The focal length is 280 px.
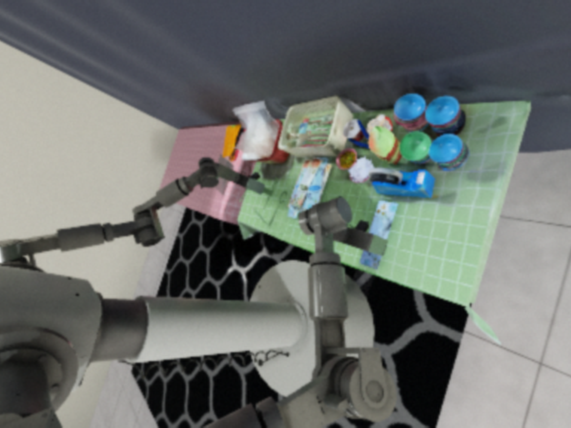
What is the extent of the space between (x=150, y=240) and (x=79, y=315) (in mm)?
491

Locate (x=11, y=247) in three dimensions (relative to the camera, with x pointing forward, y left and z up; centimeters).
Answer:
(77.6, 78.2, -9.5)

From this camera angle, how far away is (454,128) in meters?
0.760

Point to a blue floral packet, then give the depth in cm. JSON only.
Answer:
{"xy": [363, 269], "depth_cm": 86.7}

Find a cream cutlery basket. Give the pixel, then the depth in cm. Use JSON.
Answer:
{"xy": [317, 109], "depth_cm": 112.0}

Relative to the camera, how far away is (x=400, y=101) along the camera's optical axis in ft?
2.677

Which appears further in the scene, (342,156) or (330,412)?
(342,156)

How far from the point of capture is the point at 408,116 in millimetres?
814

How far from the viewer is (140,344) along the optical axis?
0.651 meters

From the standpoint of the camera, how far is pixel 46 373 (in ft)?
1.384

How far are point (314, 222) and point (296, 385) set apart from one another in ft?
2.492

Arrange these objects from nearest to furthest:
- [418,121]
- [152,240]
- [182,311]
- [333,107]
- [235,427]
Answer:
1. [235,427]
2. [182,311]
3. [418,121]
4. [152,240]
5. [333,107]

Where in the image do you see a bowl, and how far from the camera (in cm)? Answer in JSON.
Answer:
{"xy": [411, 104], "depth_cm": 81.7}

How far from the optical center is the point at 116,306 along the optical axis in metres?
0.641

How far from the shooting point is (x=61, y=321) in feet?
1.594

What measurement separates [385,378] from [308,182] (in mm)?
800

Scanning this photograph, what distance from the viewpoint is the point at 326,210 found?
0.575 meters

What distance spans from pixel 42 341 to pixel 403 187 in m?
0.857

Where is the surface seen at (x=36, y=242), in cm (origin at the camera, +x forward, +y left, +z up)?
(81.7, 74.6, -8.6)

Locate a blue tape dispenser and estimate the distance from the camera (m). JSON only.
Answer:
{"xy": [412, 180], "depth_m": 0.797}

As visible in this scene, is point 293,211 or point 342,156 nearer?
point 342,156
